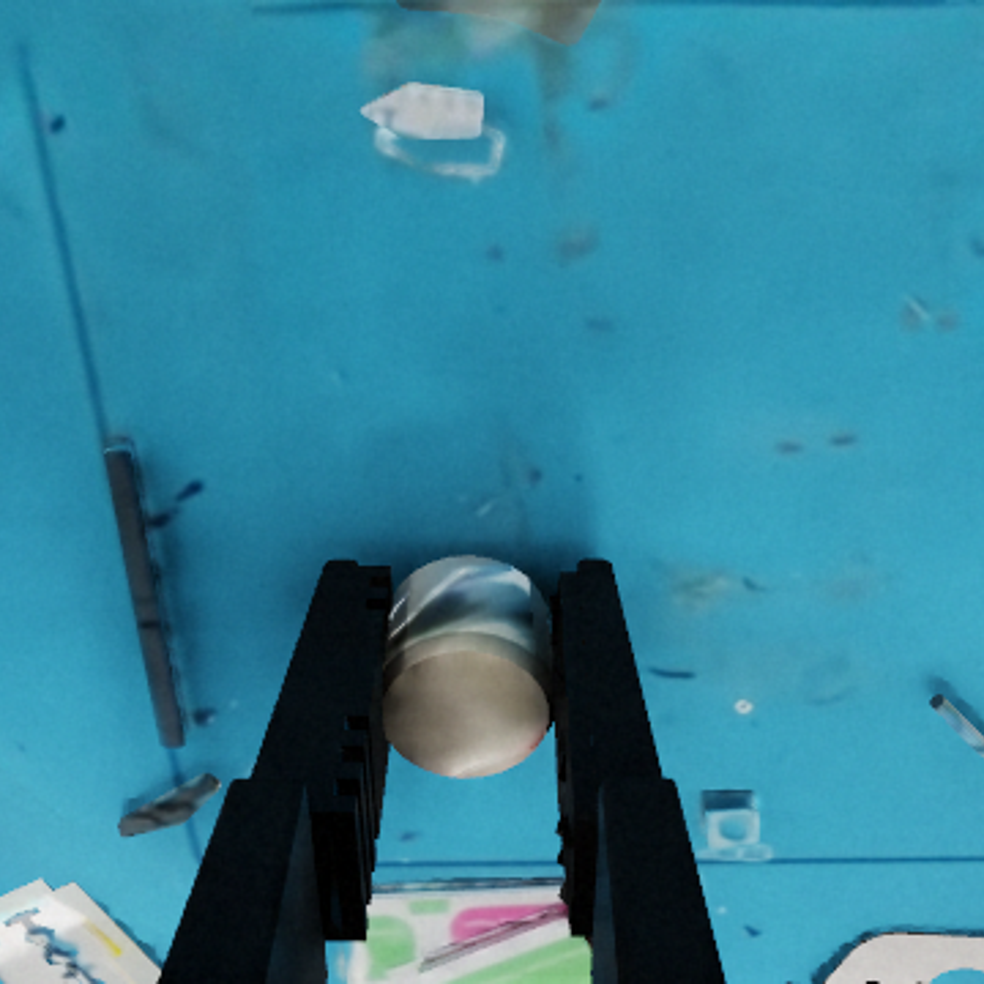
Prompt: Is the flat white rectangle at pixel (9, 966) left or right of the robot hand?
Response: left

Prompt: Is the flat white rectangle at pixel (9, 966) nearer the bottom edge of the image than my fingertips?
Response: yes

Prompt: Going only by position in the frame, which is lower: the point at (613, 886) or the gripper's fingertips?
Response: the point at (613, 886)

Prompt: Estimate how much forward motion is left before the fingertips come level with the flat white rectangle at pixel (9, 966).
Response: 7 mm

